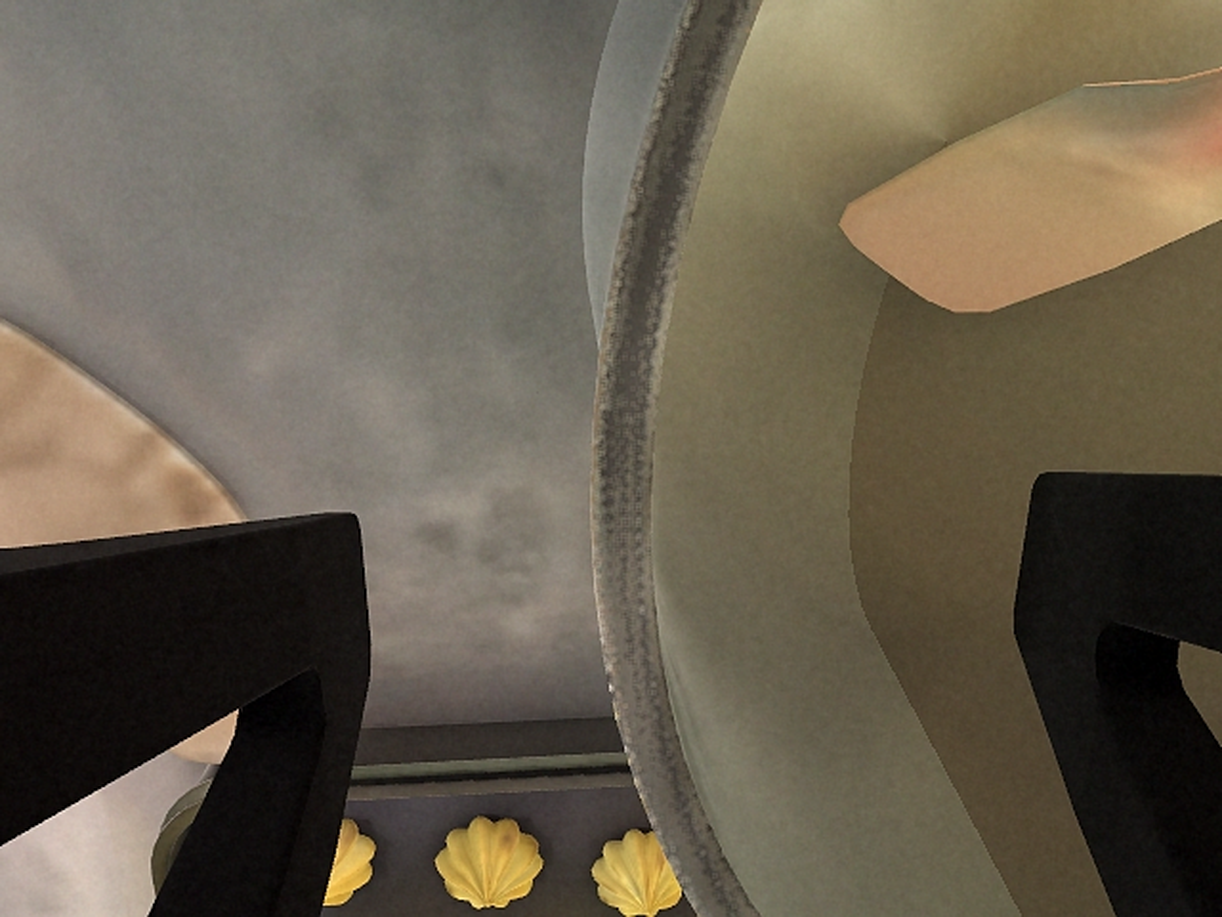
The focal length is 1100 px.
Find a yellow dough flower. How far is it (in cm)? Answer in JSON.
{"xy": [476, 851], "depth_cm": 35.6}
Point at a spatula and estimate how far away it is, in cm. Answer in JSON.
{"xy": [1028, 207], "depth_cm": 24.5}
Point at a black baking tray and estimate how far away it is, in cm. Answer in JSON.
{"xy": [577, 746], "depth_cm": 34.7}
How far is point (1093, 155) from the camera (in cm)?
22.2
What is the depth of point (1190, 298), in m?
0.29
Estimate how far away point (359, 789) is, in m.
0.32
